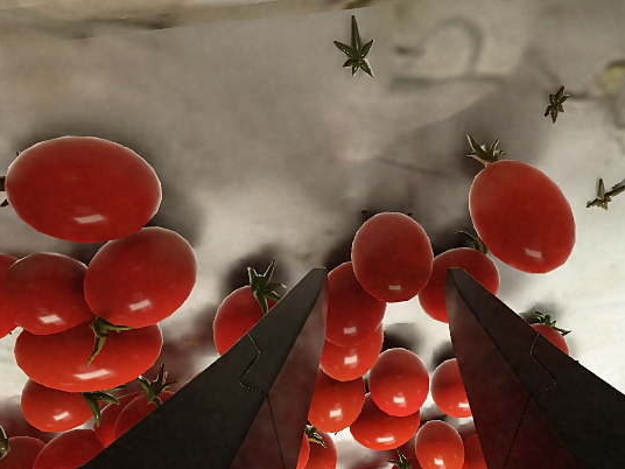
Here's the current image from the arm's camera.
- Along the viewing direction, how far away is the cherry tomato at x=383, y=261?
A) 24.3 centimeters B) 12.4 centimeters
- B
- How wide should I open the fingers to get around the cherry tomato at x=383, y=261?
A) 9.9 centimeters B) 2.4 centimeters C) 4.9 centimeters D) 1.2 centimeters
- B
